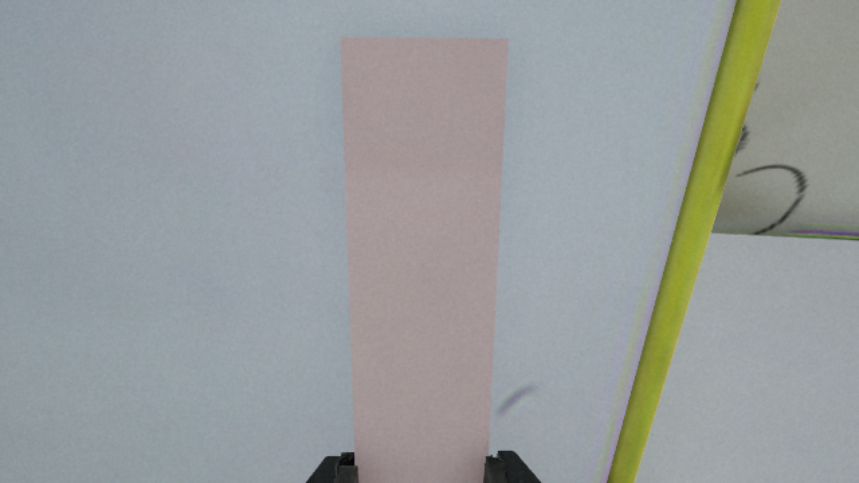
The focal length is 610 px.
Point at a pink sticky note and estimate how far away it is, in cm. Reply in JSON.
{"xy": [412, 109], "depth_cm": 7.4}
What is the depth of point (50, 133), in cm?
11.2
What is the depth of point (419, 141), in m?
0.075
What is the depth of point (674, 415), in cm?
23.9
